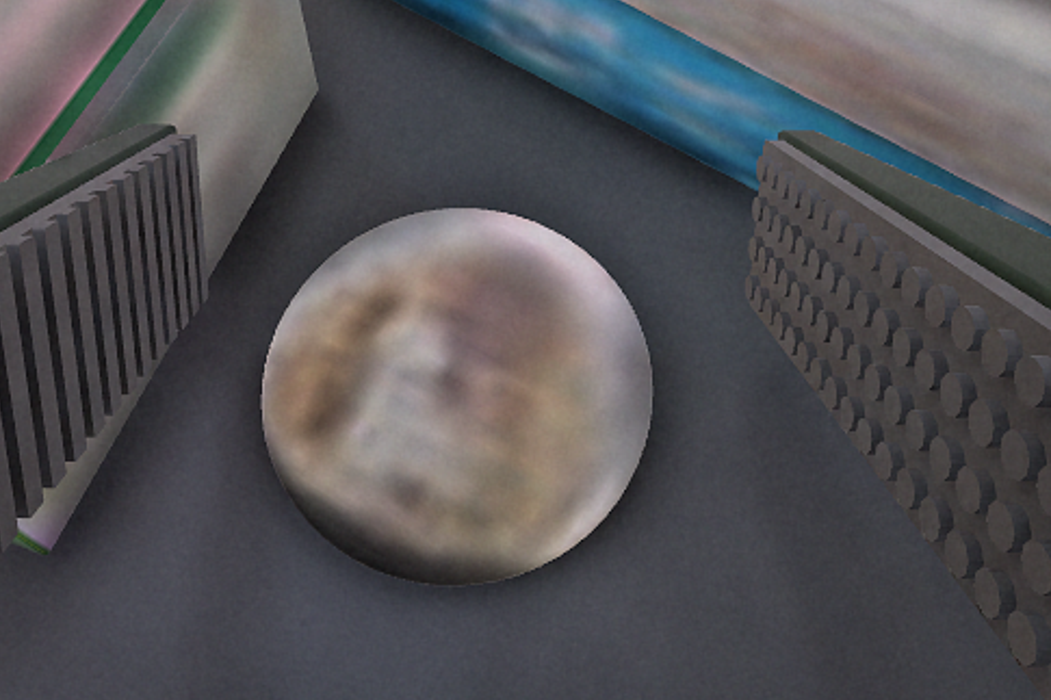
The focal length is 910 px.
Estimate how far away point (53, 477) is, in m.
0.076
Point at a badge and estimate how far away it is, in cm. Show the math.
Location: (406, 341)
Edges: (262, 396), (651, 396)
Span in the image = 651 - 262 = 389 px
True span: about 5.9 cm
Depth = focal length * true span / span in the image = 910 * 5.9 / 389 = 13.8 cm
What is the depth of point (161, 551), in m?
0.131
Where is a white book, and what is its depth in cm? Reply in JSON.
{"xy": [956, 33], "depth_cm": 11.5}
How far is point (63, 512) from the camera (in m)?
0.131
